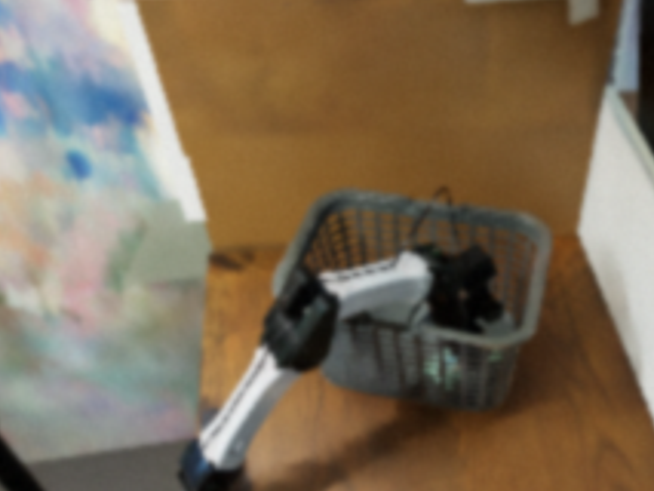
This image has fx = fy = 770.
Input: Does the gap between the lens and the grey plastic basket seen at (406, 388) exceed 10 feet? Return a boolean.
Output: false
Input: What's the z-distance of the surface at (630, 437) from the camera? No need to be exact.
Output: 4 feet
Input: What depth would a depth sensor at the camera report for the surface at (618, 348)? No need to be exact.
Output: 5 feet
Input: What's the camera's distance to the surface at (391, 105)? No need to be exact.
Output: 5 feet
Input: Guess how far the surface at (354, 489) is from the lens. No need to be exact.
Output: 4 feet
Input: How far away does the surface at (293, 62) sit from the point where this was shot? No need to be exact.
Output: 5 feet
